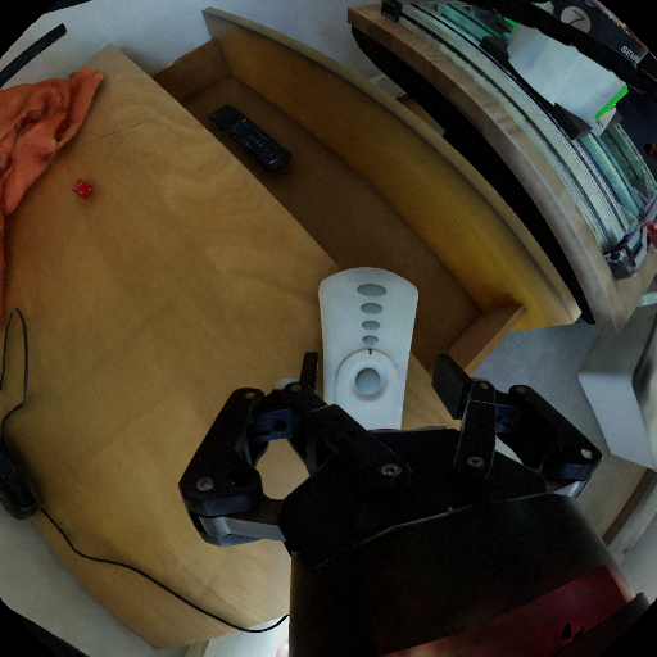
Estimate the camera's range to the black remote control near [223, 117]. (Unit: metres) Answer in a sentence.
From the lens, the black remote control near [223, 117] is about 0.413 m away.

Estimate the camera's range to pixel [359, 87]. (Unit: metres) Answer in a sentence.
From the lens, pixel [359, 87] is about 0.262 m away.

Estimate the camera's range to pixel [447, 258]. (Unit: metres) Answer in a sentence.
From the lens, pixel [447, 258] is about 0.404 m away.

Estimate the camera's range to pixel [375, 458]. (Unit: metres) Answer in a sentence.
From the lens, pixel [375, 458] is about 0.074 m away.

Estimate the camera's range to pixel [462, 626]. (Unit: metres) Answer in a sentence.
From the lens, pixel [462, 626] is about 0.020 m away.

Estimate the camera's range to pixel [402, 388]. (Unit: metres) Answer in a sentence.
From the lens, pixel [402, 388] is about 0.160 m away.

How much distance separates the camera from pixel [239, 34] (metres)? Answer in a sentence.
Relative to the camera, pixel [239, 34] sits at a depth of 0.299 m.

